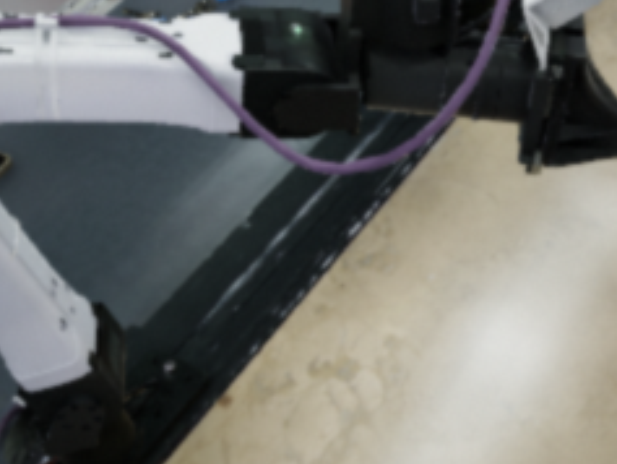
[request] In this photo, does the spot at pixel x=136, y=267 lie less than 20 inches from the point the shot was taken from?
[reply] No.
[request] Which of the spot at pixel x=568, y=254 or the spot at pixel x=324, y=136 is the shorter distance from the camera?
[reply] The spot at pixel x=568, y=254.
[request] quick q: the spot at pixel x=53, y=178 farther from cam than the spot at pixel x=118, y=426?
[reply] Yes.
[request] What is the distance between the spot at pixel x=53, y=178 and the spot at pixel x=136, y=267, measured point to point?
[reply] 7.1 inches.
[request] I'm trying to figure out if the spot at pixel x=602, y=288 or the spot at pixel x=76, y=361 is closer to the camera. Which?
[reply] The spot at pixel x=76, y=361.
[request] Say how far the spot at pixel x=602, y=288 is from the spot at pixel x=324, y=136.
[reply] 14.3 inches.
